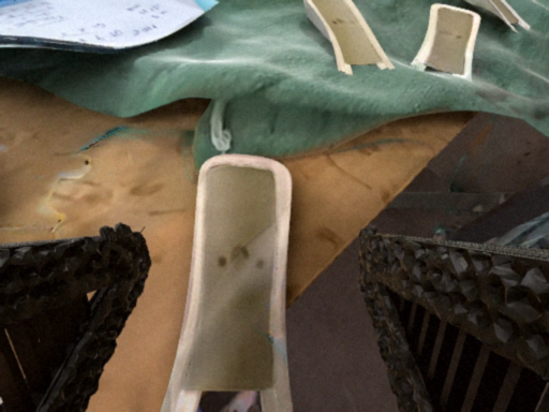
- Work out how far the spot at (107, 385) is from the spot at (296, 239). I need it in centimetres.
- 10 centimetres.
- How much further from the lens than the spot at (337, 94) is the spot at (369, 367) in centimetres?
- 58 centimetres.
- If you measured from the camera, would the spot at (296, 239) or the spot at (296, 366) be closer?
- The spot at (296, 239).
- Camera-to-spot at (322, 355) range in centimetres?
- 76 centimetres.
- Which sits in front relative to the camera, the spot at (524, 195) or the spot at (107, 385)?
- The spot at (107, 385).
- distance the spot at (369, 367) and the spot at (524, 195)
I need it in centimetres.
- 57 centimetres.
